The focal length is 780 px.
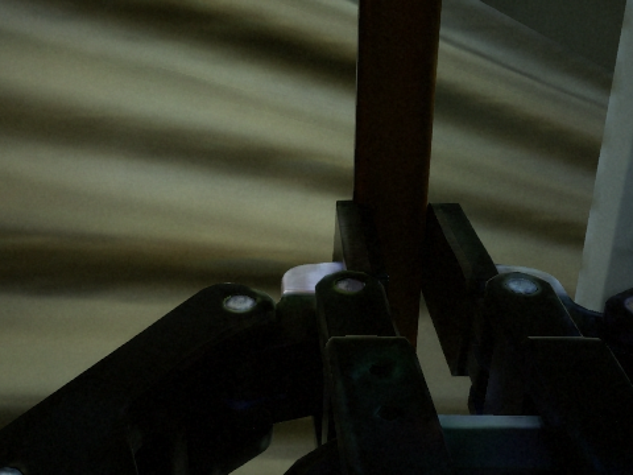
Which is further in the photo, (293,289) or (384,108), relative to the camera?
(384,108)

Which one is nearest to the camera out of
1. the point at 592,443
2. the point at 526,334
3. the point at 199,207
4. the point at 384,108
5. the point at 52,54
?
the point at 592,443

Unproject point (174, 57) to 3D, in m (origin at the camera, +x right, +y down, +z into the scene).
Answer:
(-0.088, -0.111, 0.478)

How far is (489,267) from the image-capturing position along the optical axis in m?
0.143

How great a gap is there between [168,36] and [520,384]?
41.0cm

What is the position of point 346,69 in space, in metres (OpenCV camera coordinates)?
(0.019, -0.107, 0.496)

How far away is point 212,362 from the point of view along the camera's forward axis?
113 mm

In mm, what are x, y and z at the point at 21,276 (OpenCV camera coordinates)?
(-185, 24, 482)

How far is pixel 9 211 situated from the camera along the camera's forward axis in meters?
0.453

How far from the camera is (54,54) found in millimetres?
451

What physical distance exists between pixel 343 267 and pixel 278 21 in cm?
35.0

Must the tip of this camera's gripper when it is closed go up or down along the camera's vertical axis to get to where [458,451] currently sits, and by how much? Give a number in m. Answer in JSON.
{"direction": "down", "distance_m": 0.025}

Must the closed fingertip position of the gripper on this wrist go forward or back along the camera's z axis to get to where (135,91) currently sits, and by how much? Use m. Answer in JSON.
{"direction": "forward", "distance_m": 0.283}

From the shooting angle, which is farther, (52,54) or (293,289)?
(52,54)

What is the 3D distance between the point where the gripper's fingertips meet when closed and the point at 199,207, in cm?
32.3

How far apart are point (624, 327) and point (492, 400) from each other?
23mm

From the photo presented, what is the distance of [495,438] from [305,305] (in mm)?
45

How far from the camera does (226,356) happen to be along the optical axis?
0.379 feet

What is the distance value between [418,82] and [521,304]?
0.054 meters

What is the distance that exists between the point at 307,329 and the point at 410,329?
0.059m

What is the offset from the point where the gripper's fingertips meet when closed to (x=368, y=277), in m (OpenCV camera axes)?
(-0.009, 0.006, -0.044)

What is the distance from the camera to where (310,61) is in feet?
1.612

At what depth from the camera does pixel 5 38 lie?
0.444 m

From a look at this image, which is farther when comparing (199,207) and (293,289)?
(199,207)

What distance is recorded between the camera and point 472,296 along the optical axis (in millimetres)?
139

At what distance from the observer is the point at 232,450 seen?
12.5 centimetres

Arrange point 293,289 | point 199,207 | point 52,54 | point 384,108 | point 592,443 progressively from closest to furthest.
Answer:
point 592,443 → point 293,289 → point 384,108 → point 52,54 → point 199,207
